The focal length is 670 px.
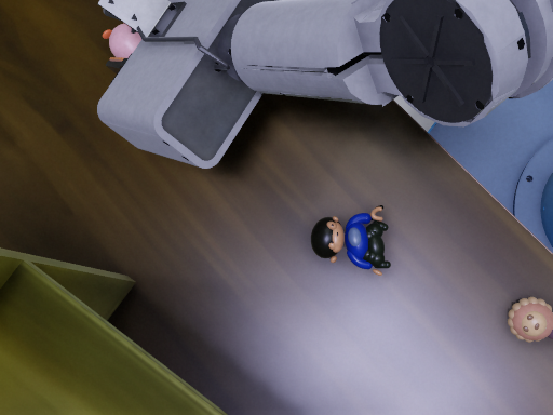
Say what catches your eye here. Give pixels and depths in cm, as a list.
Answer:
- lion toy (528,311): 43.1 cm

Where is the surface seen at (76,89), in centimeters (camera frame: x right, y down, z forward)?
(-15.6, -9.2, 52.3)

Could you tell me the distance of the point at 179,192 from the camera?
1.629 ft

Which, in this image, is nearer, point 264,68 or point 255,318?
point 264,68

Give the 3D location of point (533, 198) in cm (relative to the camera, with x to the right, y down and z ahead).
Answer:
(34.5, -1.2, 90.3)

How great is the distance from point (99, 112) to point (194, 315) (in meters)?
0.159

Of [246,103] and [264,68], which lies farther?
[246,103]

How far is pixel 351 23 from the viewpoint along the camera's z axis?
0.894ft

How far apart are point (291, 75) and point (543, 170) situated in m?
0.701

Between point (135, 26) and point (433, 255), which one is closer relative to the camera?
point (135, 26)

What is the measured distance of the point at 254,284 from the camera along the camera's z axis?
477 mm

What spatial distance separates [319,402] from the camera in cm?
45.6

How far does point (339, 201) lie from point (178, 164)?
123 mm

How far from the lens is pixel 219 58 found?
0.347m

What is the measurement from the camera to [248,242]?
483mm

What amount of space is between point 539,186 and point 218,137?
2.172 feet

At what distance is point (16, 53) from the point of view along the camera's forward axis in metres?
0.536

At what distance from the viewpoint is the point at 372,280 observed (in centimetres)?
46.7
